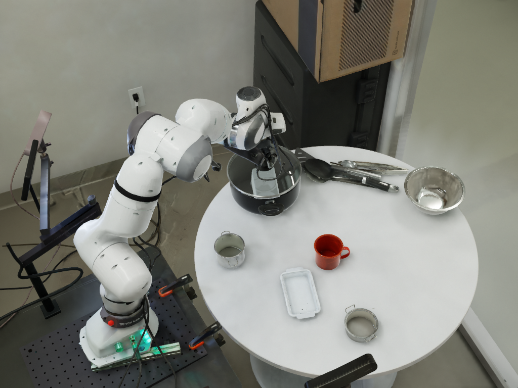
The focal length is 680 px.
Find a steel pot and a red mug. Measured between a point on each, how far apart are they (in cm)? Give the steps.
Steel pot: at (230, 247), depth: about 220.2 cm
Red mug: at (331, 247), depth: about 216.2 cm
Difference across the image: about 32.4 cm
Depth difference = 220.2 - 216.2 = 4.0 cm
Distance = sqrt(difference across the image^2 + depth difference^2) = sqrt(32.4^2 + 4.0^2) = 32.6 cm
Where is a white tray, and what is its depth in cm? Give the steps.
Position in the image: (302, 304)
Opposite edges: (284, 296), (315, 289)
Apparent size = sqrt((315 - 284)^2 + (296 - 289)^2) = 32 px
True size: about 9.9 cm
Distance from the camera = focal length * true size / apparent size = 680 * 9.9 / 32 = 210.4 cm
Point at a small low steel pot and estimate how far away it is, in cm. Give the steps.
Position in the image: (359, 329)
Opposite edges: (343, 323), (378, 323)
Apparent size = 378 - 343 = 35 px
True size: about 10.0 cm
Distance from the camera = focal length * true size / apparent size = 680 * 10.0 / 35 = 194.3 cm
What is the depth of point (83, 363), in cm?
191.4
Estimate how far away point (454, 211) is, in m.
2.27
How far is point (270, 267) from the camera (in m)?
2.15
